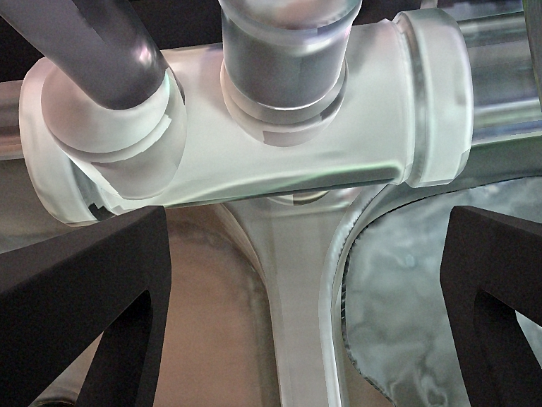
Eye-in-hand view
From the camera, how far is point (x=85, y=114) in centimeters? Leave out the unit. 15.6
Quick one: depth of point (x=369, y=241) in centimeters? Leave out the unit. 28.4
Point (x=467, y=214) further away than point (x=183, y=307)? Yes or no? no
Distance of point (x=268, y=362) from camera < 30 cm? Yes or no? no
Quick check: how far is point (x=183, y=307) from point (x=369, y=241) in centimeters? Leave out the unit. 20.4
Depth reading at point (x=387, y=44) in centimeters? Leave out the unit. 18.1
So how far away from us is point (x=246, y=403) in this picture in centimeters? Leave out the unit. 41.1
